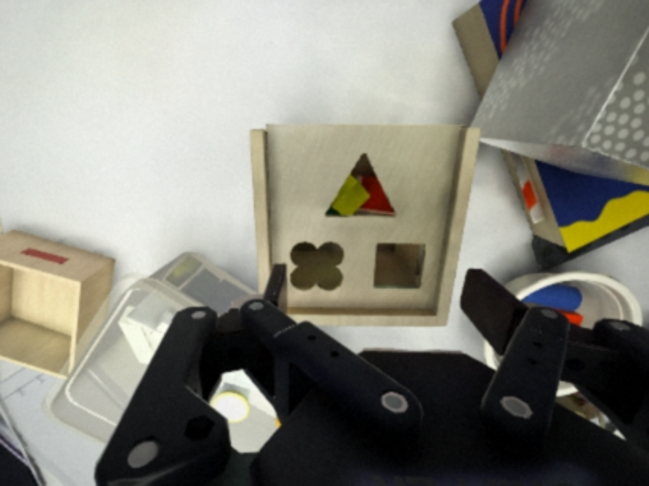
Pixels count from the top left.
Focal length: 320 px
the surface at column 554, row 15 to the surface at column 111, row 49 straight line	364 millimeters
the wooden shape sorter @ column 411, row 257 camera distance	302 millimeters
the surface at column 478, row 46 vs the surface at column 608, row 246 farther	the surface at column 608, row 246
